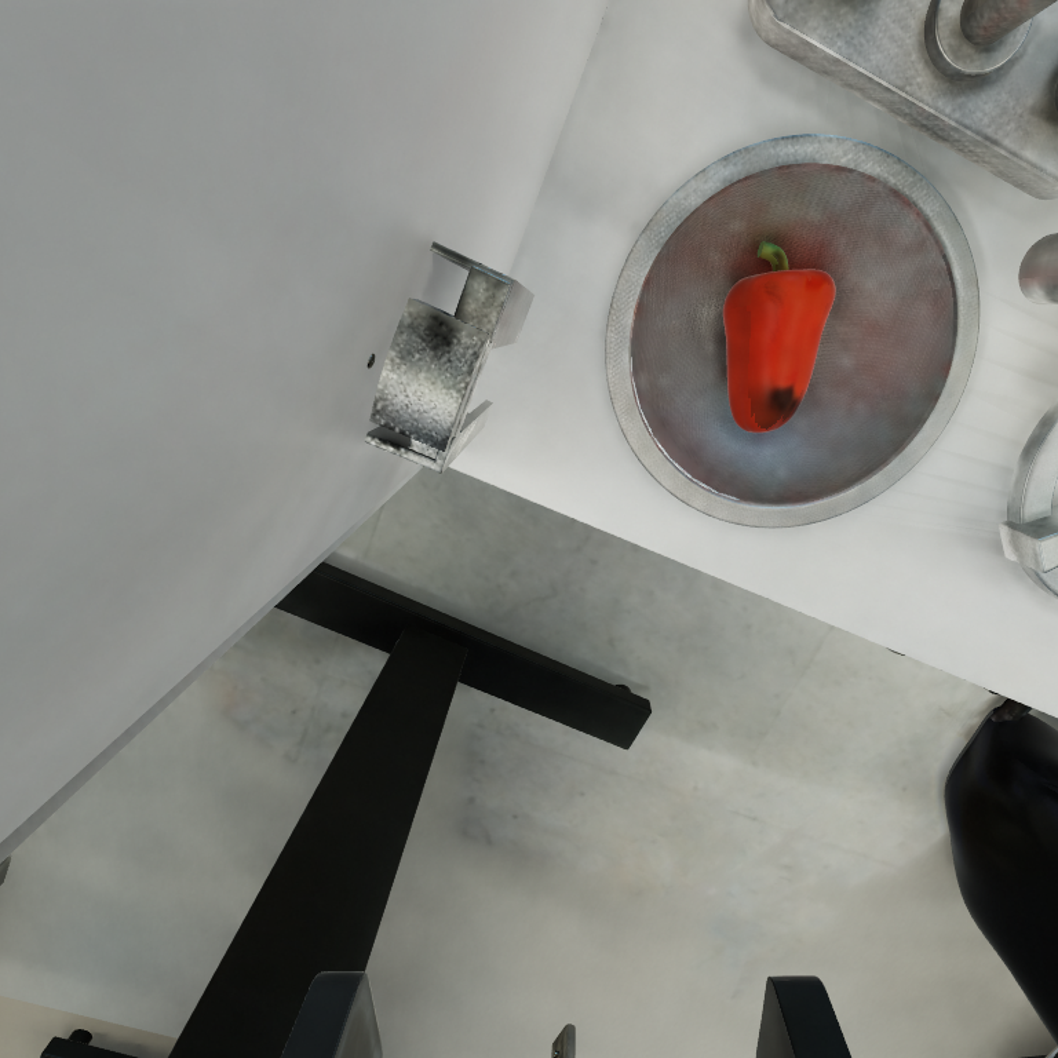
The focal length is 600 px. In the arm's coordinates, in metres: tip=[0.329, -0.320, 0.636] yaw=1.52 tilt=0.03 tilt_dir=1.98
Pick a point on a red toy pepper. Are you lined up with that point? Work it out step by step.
Red toy pepper: pixel (762, 335)
Spot straight below the gripper: (574, 412)
Error right in the picture ≈ 0.088 m
Error up in the picture ≈ 0.093 m
Picture right, in the arm's axes = (cos(yaw), sin(yaw)) = (cos(1.52), sin(1.52)) = (0.051, 0.999)
Picture up, in the arm's axes = (-sin(yaw), cos(yaw)) = (-0.999, 0.051)
Move = error right × picture right + error up × picture up = 0.088 × (0.051, 0.999) + 0.093 × (-0.999, 0.051) = (-0.088, 0.093) m
New position = tip + move = (0.329, -0.320) + (-0.088, 0.093) = (0.241, -0.227) m
Distance to move = √((-0.088)² + 0.093²) = 0.128 m
Lined up (within 0.02 m)? 0.128 ≥ 0.02, so no
